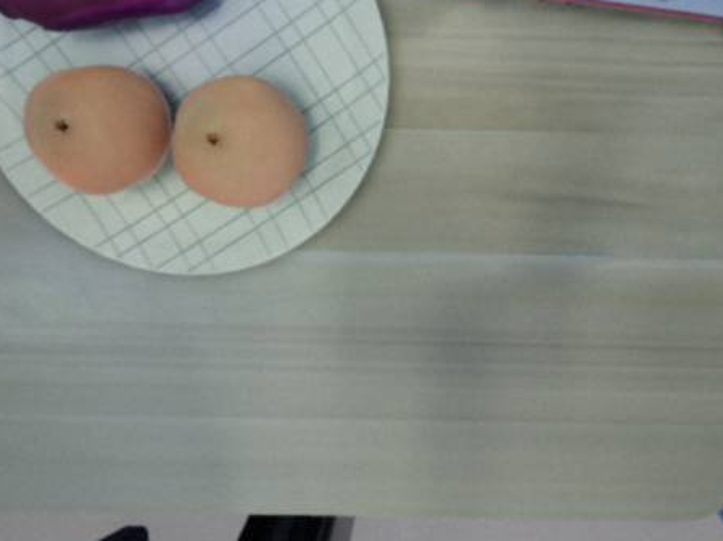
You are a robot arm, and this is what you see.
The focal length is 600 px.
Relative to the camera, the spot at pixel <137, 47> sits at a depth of 0.376 metres.
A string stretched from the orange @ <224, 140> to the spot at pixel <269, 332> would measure 0.150 metres.
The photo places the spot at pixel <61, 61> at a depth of 0.386 metres.
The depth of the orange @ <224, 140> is 0.323 metres.
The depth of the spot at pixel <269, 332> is 0.427 metres.
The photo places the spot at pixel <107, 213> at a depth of 0.411 metres.
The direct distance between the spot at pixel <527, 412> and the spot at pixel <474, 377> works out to 0.046 metres.
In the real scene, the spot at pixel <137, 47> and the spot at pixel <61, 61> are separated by 0.047 metres, point to point.
